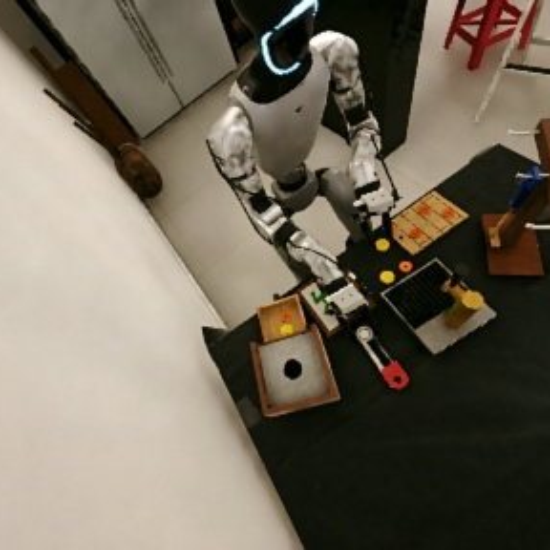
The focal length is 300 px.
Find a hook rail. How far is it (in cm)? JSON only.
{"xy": [507, 256], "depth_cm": 62.7}
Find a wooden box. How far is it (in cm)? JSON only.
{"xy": [270, 382], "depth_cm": 60.8}
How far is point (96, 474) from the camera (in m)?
0.307
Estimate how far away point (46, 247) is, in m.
0.542
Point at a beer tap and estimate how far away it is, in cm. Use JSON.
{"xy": [465, 316], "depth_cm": 51.7}
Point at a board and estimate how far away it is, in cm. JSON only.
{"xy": [415, 220], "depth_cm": 73.1}
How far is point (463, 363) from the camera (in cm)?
58.2
